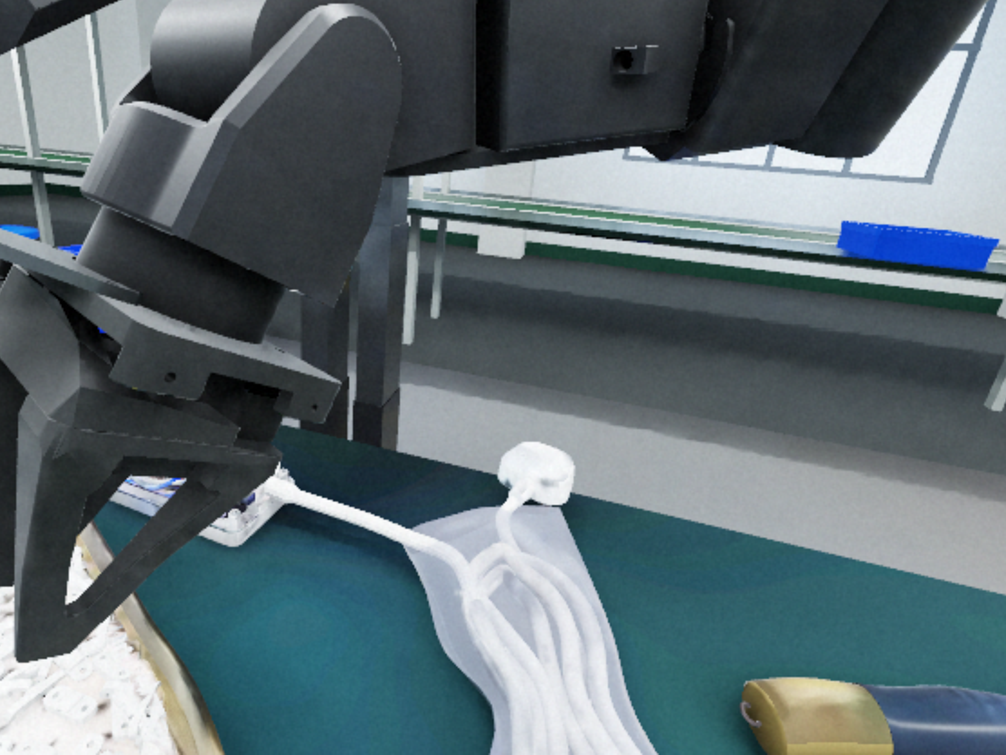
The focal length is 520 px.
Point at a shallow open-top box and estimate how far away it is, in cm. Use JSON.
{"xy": [170, 663], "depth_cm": 20.9}
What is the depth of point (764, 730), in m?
0.22
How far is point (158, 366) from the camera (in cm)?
11.2
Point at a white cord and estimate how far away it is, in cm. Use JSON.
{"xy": [418, 540], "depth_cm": 29.4}
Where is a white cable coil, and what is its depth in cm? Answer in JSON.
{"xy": [558, 668], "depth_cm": 22.4}
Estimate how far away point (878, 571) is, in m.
0.33
